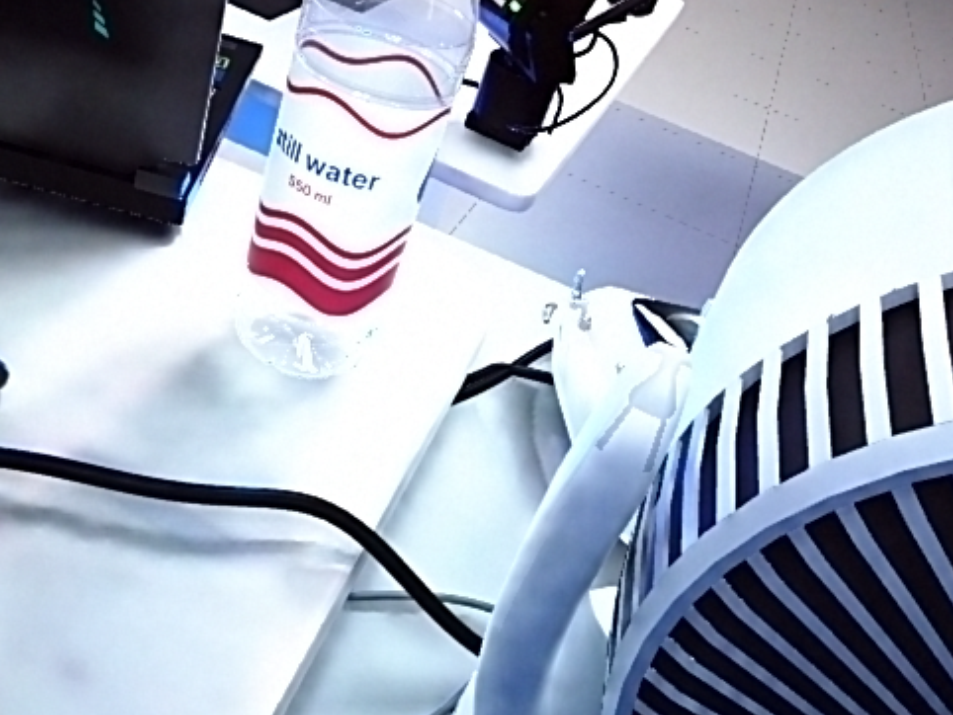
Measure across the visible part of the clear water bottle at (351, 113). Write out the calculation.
True span ≈ 6.2 cm
Endpoints: (283, 92), (440, 142)
Span in pixels = √((440 - 283)² + (142 - 92)²) = 165 px
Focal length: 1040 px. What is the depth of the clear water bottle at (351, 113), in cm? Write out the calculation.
Distance from the camera = focal length · true span / span in pixels = 1040 · 6.2 / 165 = 39.1 cm
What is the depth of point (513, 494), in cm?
50.4
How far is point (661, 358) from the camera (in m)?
0.197
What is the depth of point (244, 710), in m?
0.311
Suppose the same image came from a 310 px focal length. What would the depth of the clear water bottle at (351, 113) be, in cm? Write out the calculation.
Distance from the camera = focal length · true span / span in pixels = 310 · 6.2 / 165 = 11.6 cm
